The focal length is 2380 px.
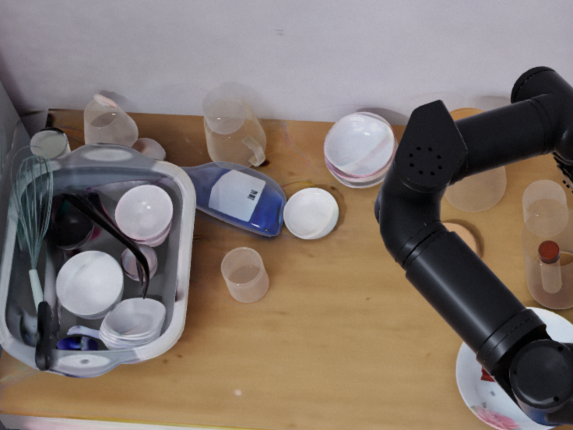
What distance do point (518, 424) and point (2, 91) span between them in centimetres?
94.8

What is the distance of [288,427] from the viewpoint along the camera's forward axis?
3.54 meters

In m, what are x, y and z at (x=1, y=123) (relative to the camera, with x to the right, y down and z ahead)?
(-0.442, -0.142, 3.680)

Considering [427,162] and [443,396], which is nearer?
[427,162]

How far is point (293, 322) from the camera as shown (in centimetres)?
361.1

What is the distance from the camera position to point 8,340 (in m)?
3.54

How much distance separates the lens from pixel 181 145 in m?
3.77

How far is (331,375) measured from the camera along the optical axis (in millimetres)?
3563

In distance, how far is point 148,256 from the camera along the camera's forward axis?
3660mm

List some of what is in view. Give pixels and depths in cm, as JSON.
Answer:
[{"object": "translucent cup", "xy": [249, 268], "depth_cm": 366.0}, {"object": "small white dish", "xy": [302, 207], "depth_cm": 368.6}, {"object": "big white bowl", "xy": [103, 285], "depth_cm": 366.3}, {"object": "clear plastic container", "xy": [230, 149], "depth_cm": 368.8}, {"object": "tall open glass jar", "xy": [543, 224], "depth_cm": 351.0}]

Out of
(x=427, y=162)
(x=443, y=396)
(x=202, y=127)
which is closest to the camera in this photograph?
(x=427, y=162)

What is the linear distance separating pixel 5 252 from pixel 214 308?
330 millimetres

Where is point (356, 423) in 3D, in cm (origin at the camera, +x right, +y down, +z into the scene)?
(10.4, 30.8, 352.4)

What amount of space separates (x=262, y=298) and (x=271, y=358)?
10.1cm

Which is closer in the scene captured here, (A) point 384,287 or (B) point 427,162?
(B) point 427,162

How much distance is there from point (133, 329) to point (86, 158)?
0.28 m

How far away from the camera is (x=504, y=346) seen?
9.474 feet

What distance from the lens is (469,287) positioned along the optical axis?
9.567 feet
